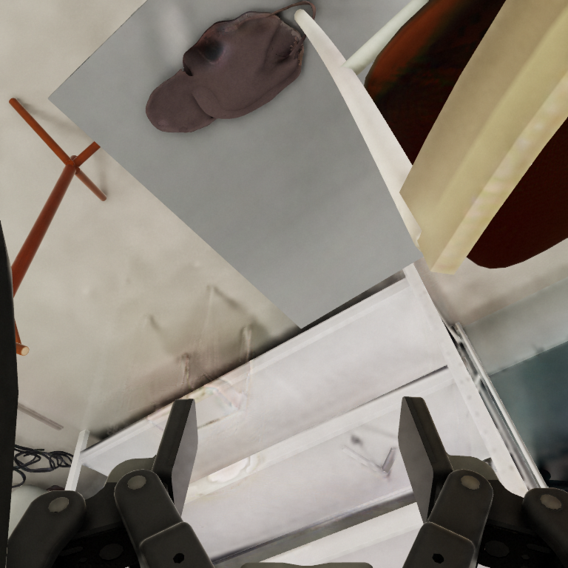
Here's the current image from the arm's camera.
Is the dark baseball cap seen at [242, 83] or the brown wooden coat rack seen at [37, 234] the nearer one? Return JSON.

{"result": "dark baseball cap"}

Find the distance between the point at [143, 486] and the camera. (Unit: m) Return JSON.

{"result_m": 0.13}

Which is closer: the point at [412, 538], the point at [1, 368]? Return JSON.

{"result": "point at [1, 368]"}

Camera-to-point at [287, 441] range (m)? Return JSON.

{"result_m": 1.79}

